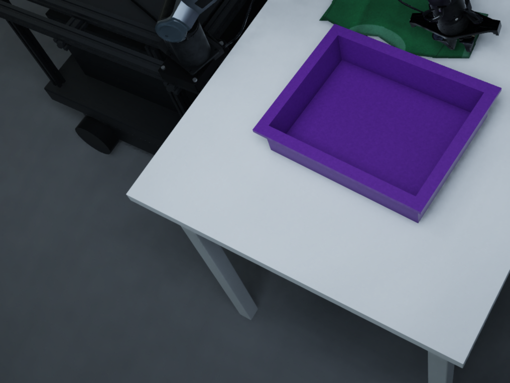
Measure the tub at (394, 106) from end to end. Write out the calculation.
Actual size ≈ 35.0 cm
Edges: (295, 73), (461, 156)
Apparent size = √((461 - 295)² + (156 - 73)²) = 186 px
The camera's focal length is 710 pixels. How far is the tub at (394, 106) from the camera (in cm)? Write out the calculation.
Distance from the camera = focal length · actual size / apparent size = 710 · 35.0 / 186 = 133.6 cm
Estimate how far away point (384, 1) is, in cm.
149.5
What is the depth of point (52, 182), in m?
2.411
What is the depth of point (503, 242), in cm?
119.3
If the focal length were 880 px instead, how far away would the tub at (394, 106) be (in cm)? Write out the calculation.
Distance from the camera = focal length · actual size / apparent size = 880 · 35.0 / 186 = 165.6 cm
